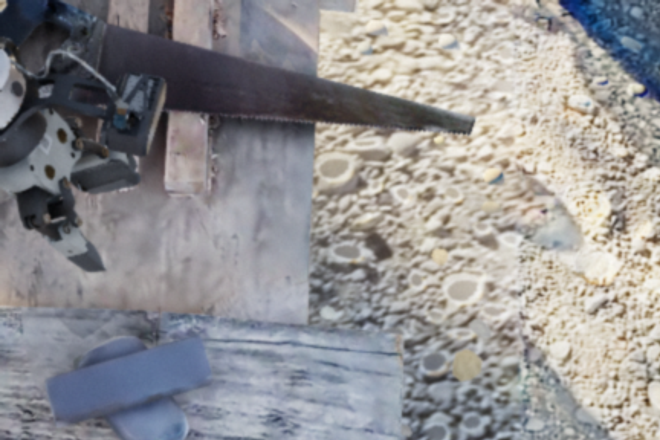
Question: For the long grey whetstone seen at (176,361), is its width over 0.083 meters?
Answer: No

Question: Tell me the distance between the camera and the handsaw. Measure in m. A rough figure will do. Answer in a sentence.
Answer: I'd say 2.0 meters.

